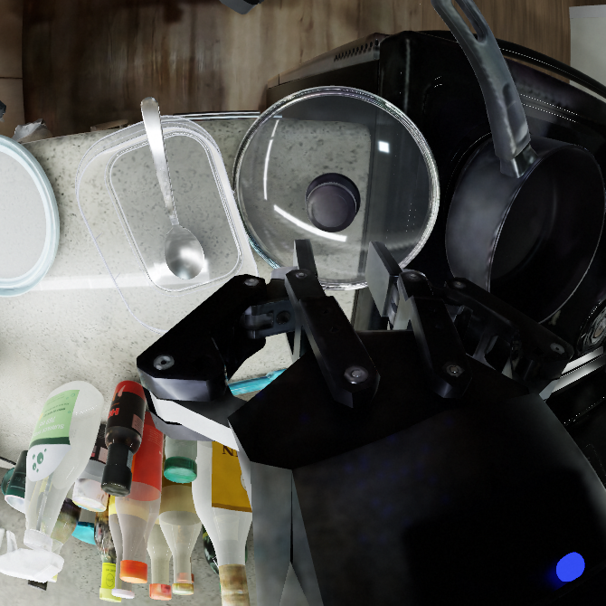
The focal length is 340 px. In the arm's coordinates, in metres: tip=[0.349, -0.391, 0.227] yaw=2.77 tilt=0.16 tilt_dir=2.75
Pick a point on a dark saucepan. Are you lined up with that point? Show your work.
Dark saucepan: pixel (545, 212)
Going straight down, the gripper lands at: (286, 189)
Offset right in the image: about 0.322 m
Offset up in the image: about -0.011 m
Image right, in the arm's axes = (cos(yaw), sin(yaw)) = (cos(2.77), sin(2.77)) = (-0.932, 0.363)
Image up, in the arm's axes = (-sin(yaw), cos(yaw)) = (-0.363, -0.932)
Move = offset right * image right + offset up * image up = 0.322 * (-0.932, 0.363) + (-0.011) * (-0.363, -0.932) = (-0.296, 0.127) m
Target = tip + move = (0.349, -0.391) + (-0.296, 0.127) = (0.053, -0.264) m
Length of the move = sqrt((-0.296)^2 + 0.127^2) = 0.322 m
Lined up (within 0.02 m)? 0.322 >= 0.02, so no
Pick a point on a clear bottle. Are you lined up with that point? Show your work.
Clear bottle: pixel (80, 405)
Going straight down, the gripper lands at: (286, 189)
Offset right in the image: about -0.256 m
Offset up in the image: about -0.253 m
Image right, in the arm's axes = (cos(yaw), sin(yaw)) = (cos(2.77), sin(2.77)) = (-0.932, 0.363)
Image up, in the arm's axes = (-sin(yaw), cos(yaw)) = (-0.363, -0.932)
Move = offset right * image right + offset up * image up = -0.256 * (-0.932, 0.363) + (-0.253) * (-0.363, -0.932) = (0.330, 0.143) m
Target = tip + move = (0.349, -0.391) + (0.330, 0.143) = (0.679, -0.248) m
Length of the move = sqrt(0.330^2 + 0.143^2) = 0.360 m
Lined up (within 0.02 m)? 0.360 >= 0.02, so no
